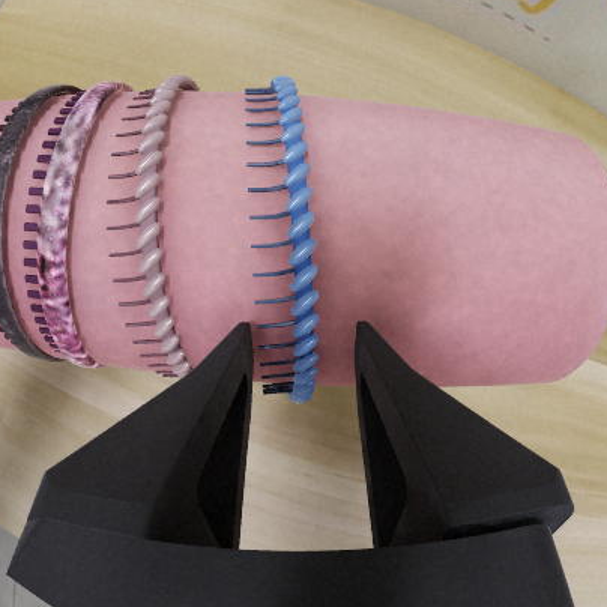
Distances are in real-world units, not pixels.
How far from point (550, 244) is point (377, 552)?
111mm

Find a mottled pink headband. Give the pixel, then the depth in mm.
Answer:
(62, 196), 110 mm

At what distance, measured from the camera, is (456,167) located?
12.0 centimetres

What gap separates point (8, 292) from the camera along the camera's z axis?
120 millimetres

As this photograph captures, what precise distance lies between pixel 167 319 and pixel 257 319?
27mm

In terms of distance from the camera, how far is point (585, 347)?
0.133 m

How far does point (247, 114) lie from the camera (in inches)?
4.95

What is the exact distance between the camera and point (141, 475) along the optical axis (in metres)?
0.054

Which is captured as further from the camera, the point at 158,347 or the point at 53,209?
the point at 158,347

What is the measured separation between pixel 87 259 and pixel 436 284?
0.338 ft

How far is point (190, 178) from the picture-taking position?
0.382 ft

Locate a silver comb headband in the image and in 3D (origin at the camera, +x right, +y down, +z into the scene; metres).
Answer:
(152, 141), at (-0.044, -0.045, 0.112)

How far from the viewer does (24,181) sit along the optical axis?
0.115 m

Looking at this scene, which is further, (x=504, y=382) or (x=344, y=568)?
(x=504, y=382)

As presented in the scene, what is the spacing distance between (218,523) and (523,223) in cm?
11.9

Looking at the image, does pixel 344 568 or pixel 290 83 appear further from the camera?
pixel 290 83

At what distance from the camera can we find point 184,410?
72 millimetres

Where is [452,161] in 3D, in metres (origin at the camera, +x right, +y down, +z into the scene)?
(0.045, -0.043, 0.121)

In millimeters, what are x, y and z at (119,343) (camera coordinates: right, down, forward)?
(-61, 14, 135)

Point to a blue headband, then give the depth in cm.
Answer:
(289, 98), 12.0 cm
